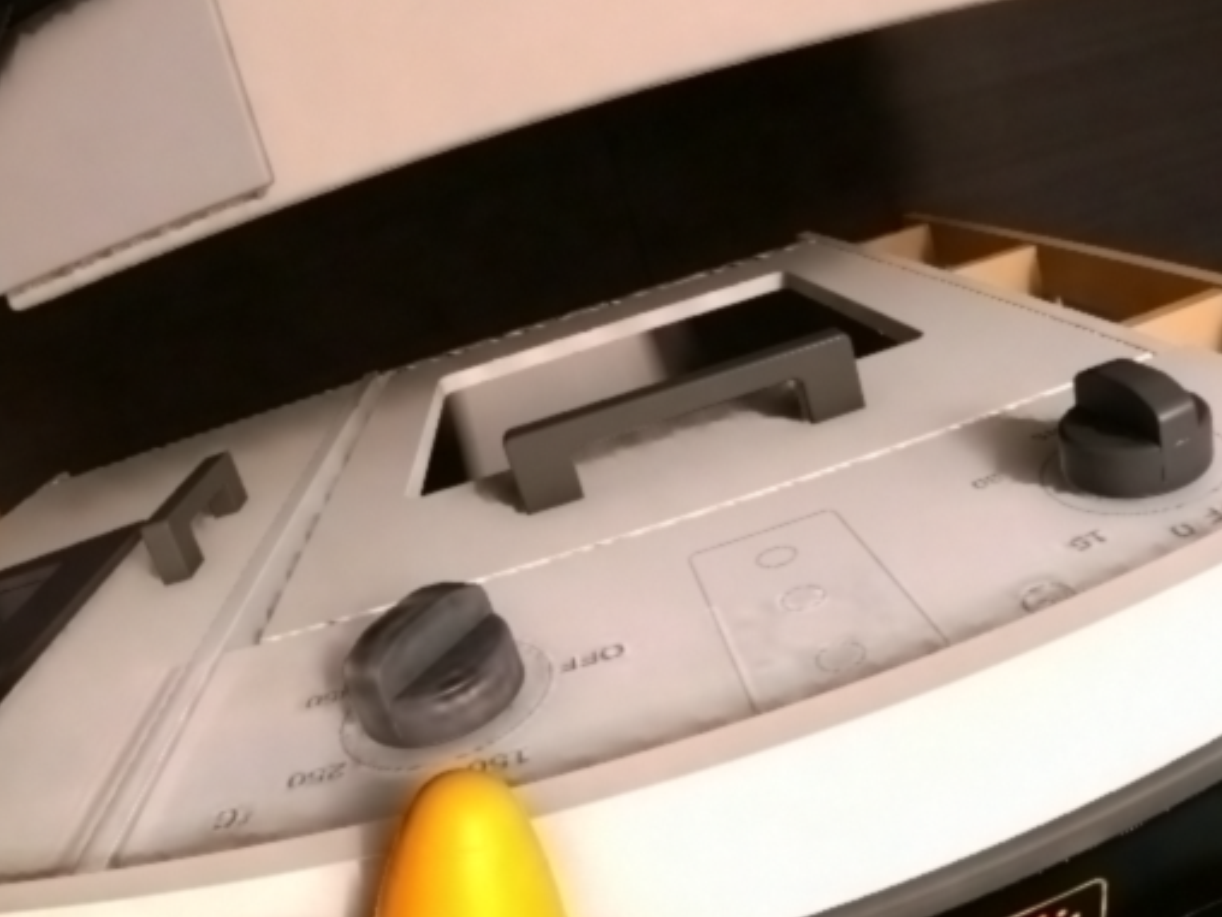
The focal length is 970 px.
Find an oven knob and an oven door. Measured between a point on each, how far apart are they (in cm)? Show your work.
Oven knob: pixel (398, 670), depth ≈ 20.1 cm
Oven door: pixel (491, 456), depth ≈ 43.1 cm
Offset in the image plane ≈ 3.5 cm
Depth offset = 43.1 − 20.1 = 23.0 cm
Straight-line distance = √(offset in the image plane² + depth offset²) = √(3.5² + 23.0²) = 23.3 cm
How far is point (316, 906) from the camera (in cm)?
15.6
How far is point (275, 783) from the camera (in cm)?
20.3
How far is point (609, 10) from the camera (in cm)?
23.7
